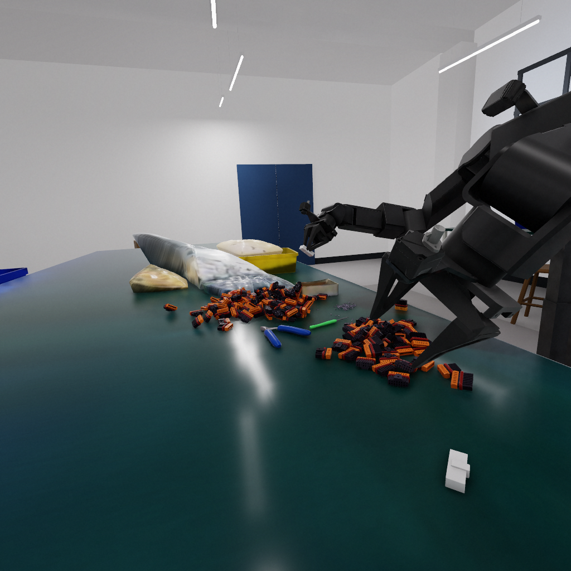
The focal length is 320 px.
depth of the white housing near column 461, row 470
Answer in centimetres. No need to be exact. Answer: Approximately 34 centimeters.
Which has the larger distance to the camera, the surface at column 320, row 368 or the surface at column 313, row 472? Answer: The surface at column 320, row 368.
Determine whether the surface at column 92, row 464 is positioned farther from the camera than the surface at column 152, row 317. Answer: Nope.
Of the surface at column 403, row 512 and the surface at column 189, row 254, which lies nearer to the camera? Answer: The surface at column 403, row 512.
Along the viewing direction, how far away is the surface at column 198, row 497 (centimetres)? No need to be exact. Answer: Approximately 34 centimeters.
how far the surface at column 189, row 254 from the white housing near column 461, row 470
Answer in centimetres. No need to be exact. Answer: Approximately 130 centimeters.
